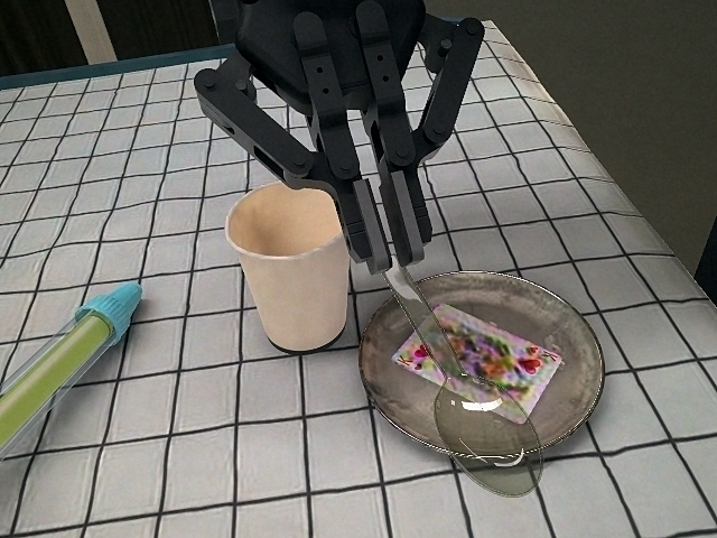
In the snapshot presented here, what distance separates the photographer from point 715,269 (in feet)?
1.702

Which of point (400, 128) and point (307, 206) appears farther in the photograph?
point (307, 206)

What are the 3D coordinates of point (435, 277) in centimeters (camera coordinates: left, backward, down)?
(-5.0, -41.2, 0.5)

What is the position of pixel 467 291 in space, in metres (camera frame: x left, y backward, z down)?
(-0.071, -0.412, 0.015)

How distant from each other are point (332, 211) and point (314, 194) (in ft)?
0.051

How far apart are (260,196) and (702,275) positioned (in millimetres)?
388

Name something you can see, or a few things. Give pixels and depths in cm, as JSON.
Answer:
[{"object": "clear grey spoon", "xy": [515, 469], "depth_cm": 19.5}]

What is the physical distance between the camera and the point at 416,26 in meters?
0.270

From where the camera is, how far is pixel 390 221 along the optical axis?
27.3cm

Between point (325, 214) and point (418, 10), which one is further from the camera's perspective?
point (325, 214)

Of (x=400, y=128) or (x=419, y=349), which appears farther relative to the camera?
(x=419, y=349)

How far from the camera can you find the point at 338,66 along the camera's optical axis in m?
0.262

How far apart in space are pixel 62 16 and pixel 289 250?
0.722m

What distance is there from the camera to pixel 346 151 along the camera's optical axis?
25.7 centimetres

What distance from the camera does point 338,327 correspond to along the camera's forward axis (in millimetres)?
390

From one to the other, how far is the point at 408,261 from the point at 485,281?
16.5 cm

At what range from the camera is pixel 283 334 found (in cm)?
37.8

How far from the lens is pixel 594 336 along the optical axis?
36.4cm
